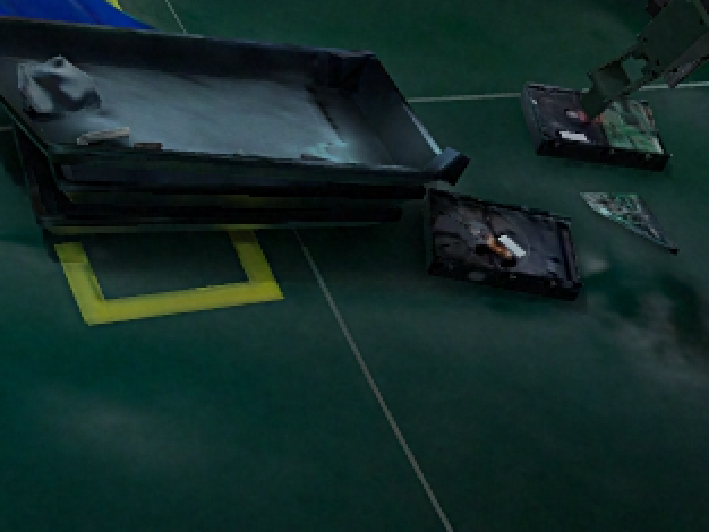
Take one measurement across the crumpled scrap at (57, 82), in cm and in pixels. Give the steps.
Actual size ≈ 5.1 cm
Edges: (53, 59), (62, 112)
Size in pixels = √((62 - 53)² + (112 - 59)²) = 54 px
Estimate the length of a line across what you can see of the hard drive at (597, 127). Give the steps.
Actual size ≈ 14.8 cm
Edges: (523, 117), (658, 136)
Size in pixels = √((658 - 523)² + (136 - 117)²) = 136 px
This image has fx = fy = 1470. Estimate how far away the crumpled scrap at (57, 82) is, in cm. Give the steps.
Depth = focal length × actual size / size in pixels = 1470 × 5.1 / 54 = 138.8 cm
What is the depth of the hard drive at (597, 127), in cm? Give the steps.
Depth = focal length × actual size / size in pixels = 1470 × 14.8 / 136 = 160.0 cm
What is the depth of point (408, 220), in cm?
144.3
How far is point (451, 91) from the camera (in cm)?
163.5
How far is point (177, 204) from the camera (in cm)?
133.6
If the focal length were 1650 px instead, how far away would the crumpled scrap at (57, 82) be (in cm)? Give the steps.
Depth = focal length × actual size / size in pixels = 1650 × 5.1 / 54 = 155.8 cm
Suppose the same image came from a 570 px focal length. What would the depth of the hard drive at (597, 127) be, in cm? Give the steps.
Depth = focal length × actual size / size in pixels = 570 × 14.8 / 136 = 62.0 cm
